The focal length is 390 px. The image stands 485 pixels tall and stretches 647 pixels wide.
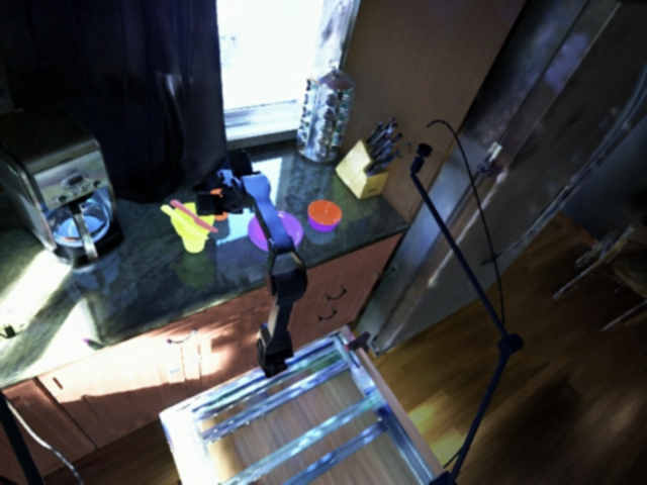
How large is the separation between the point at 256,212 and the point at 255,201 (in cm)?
2.5

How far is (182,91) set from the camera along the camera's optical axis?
1.18 metres

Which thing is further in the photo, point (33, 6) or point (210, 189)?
point (210, 189)

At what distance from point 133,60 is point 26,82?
0.26 m

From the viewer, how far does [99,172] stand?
99.3 cm

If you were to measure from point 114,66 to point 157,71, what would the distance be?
116mm

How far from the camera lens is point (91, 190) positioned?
1004mm

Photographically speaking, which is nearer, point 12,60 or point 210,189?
point 12,60

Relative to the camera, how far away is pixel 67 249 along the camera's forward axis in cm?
110.5

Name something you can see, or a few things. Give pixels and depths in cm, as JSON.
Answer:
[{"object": "yellow plastic table knife", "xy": [194, 230], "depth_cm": 110.2}, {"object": "wooden knife block", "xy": [373, 155], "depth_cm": 140.9}, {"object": "orange bowl", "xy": [315, 211], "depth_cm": 143.0}, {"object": "coffee maker", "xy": [38, 171], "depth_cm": 87.5}]

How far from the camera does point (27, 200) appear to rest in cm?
93.6

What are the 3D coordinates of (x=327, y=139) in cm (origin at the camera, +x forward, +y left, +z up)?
(153.9, -1.4, 40.1)

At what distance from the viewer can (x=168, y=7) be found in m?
1.01

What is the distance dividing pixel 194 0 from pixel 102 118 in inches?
17.07

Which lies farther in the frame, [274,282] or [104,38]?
[104,38]

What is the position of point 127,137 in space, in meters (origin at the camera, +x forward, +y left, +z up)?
(1.232, 0.612, 0.327)

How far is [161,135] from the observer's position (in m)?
1.28

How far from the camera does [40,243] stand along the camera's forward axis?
1.12 m
